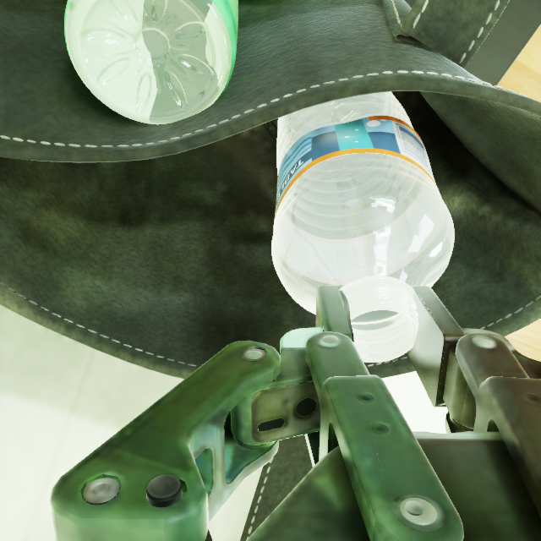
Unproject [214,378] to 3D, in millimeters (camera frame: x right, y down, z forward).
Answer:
(-12, 23, 109)

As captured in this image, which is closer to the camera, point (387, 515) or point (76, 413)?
point (387, 515)

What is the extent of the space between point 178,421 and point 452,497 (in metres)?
0.048

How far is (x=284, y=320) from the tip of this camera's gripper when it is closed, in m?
0.137

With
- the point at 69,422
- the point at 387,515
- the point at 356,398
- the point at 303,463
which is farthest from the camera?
the point at 69,422

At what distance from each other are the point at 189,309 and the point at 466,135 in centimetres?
18.7

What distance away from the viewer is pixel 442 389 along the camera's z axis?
0.450ft

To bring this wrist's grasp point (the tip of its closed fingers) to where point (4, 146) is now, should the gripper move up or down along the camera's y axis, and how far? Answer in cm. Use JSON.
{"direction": "up", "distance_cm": 6.3}

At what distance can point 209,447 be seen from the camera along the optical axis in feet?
0.329

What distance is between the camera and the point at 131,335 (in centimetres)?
26.1

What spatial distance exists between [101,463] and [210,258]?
0.259 metres

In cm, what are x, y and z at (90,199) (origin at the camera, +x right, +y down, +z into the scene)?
(-11.4, -4.5, 33.0)

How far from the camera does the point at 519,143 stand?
235 millimetres

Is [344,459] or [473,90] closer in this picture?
[344,459]

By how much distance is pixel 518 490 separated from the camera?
0.083 m

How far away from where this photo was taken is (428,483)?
75 millimetres

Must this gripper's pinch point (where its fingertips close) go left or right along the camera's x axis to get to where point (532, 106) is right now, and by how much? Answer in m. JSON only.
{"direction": "right", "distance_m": 0.060}

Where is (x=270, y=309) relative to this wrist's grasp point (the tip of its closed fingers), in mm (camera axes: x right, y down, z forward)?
(-33, 9, 141)

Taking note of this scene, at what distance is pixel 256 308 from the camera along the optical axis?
0.311 metres

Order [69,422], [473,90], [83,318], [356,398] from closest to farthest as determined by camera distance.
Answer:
[356,398]
[473,90]
[83,318]
[69,422]

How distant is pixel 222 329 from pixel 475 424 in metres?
0.194

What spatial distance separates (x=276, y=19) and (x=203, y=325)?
0.535 ft

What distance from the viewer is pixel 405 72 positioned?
18.2cm

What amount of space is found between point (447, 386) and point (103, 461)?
89 mm

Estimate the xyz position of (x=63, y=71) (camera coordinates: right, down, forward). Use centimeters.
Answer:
(-9.3, -8.9, 23.3)

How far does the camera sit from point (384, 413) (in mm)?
90
